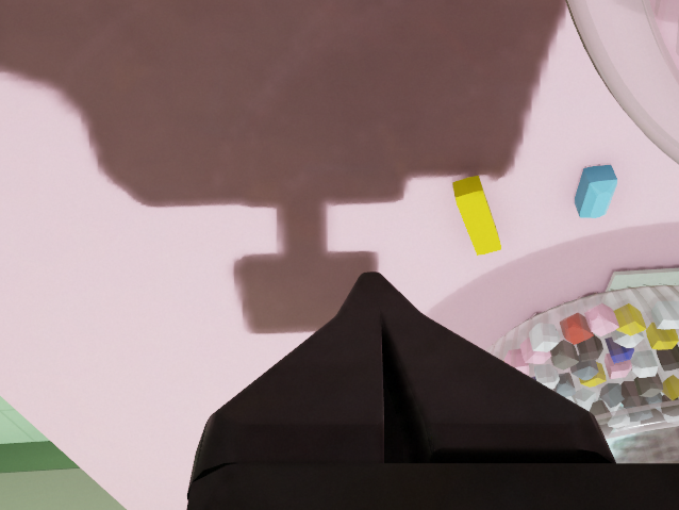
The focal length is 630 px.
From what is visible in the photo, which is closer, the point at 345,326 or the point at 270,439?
the point at 270,439

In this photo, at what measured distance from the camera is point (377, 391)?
0.243 feet

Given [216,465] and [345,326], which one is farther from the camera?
[345,326]

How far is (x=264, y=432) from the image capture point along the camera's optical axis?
65 millimetres

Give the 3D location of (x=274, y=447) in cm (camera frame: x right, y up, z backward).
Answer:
(-0.7, -1.9, -6.3)

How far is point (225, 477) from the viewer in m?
0.061

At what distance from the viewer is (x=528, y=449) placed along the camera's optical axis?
63 mm

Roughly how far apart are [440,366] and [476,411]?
0.044ft

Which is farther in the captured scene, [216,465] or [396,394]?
[396,394]

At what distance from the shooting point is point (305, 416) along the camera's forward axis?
0.222ft

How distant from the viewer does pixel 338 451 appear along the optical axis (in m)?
0.063

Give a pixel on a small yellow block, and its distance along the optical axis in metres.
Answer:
(481, 212), 0.177 metres

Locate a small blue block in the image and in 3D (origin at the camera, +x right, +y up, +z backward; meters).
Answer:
(603, 186), at (0.071, 0.018, -0.169)

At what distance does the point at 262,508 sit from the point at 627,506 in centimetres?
3.4

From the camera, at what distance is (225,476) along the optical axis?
2.39 inches

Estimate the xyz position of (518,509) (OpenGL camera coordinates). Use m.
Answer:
(0.017, -0.024, -0.059)

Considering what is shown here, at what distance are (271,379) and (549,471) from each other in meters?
0.034

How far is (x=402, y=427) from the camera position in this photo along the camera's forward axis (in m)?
0.083

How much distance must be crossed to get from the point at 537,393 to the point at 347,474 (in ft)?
0.086
